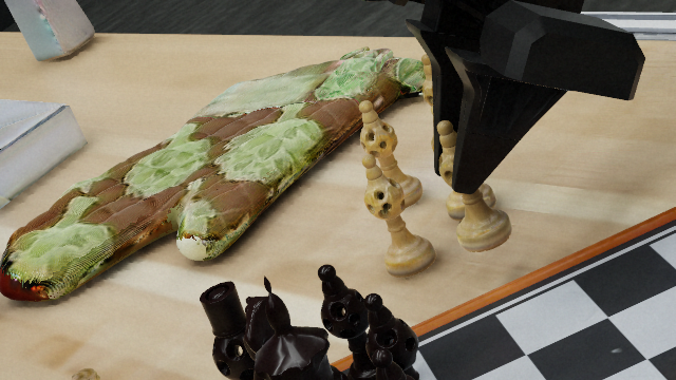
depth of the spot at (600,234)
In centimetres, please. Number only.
70.3

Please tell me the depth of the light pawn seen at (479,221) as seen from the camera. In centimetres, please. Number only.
67.6

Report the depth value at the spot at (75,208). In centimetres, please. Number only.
91.7

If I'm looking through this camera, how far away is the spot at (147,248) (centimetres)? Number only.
89.3

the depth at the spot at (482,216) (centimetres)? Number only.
67.6

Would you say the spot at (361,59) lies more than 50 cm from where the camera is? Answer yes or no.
yes

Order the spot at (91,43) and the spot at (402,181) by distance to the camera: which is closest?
spot at (402,181)

